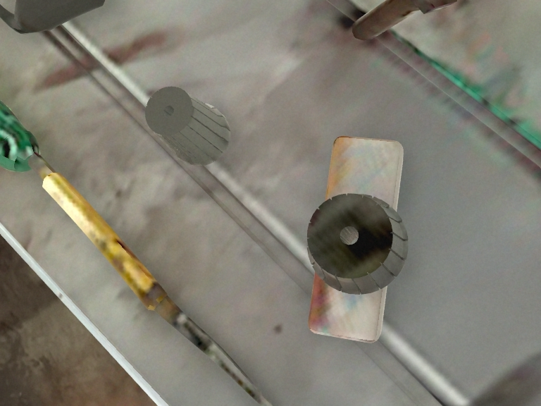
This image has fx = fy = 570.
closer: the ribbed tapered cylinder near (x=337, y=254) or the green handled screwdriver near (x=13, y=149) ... The ribbed tapered cylinder.
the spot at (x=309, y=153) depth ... 0.306 meters.
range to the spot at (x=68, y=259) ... 0.329 meters.
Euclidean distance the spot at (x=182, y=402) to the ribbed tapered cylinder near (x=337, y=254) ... 0.141 meters.
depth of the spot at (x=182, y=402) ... 0.302 meters.
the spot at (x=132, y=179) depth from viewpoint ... 0.327 meters.
